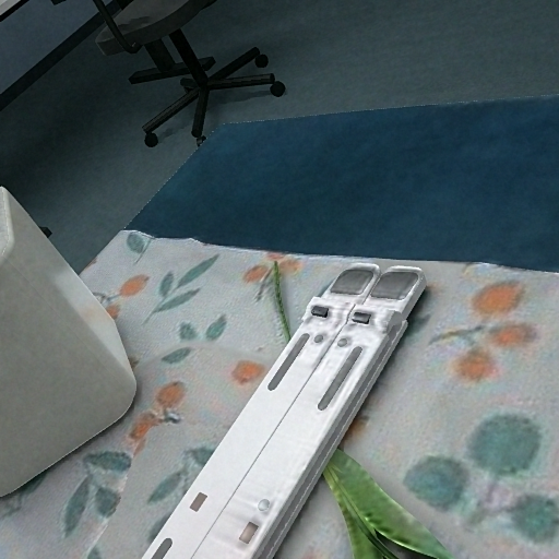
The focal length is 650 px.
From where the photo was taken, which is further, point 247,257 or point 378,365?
point 247,257

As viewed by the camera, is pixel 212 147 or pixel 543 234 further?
pixel 212 147

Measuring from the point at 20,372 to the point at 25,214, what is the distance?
123 millimetres

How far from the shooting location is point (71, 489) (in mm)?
432

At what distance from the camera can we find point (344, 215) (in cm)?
51.7

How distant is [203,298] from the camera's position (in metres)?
0.52

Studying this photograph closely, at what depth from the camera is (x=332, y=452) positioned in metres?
0.35

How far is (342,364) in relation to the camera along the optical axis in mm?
376

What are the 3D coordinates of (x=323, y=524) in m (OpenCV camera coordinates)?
(0.022, 0.124, 0.332)

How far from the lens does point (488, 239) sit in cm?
42.7

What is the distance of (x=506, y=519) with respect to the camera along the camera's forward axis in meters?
0.29

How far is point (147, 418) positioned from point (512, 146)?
329 millimetres

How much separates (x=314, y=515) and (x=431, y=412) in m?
0.08

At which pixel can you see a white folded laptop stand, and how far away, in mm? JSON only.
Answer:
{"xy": [298, 389], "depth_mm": 378}

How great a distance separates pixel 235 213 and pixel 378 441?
29.8 cm

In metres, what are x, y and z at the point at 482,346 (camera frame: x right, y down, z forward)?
(0.114, 0.038, 0.367)

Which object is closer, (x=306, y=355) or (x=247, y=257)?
(x=306, y=355)

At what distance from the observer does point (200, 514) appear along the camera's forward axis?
0.35 metres
